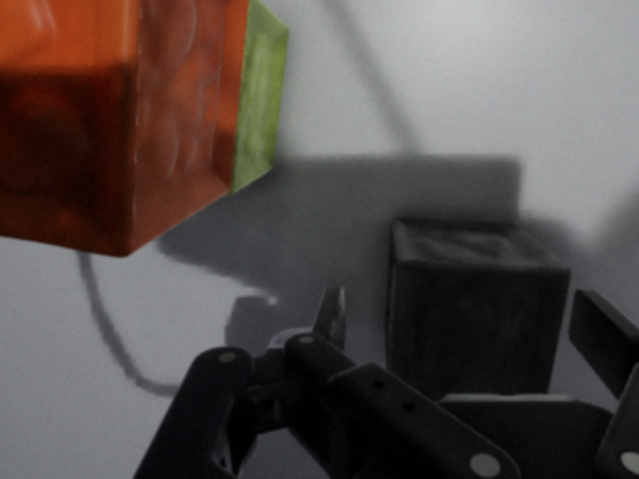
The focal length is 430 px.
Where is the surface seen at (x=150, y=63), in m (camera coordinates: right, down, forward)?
(-0.027, -0.030, 0.078)

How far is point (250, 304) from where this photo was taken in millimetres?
198

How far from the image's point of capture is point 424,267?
0.125m

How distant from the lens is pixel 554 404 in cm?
8.7

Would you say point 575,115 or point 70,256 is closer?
point 575,115

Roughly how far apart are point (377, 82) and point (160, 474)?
0.459 ft

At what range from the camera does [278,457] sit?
0.223 meters

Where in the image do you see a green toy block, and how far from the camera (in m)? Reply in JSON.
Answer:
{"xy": [261, 40], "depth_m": 0.138}

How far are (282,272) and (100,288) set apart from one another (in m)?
0.079

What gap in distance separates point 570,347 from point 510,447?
0.443 ft

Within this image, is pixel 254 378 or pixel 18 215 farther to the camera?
pixel 254 378

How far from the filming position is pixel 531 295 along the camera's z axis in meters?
0.125

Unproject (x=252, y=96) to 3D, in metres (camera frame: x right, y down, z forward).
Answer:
(-0.019, -0.045, 0.140)

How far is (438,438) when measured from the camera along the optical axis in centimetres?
7.3

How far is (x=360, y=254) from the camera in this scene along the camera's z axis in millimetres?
184

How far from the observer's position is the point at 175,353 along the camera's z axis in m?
0.210

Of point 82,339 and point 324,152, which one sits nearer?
point 324,152

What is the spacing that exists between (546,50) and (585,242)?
8.1cm
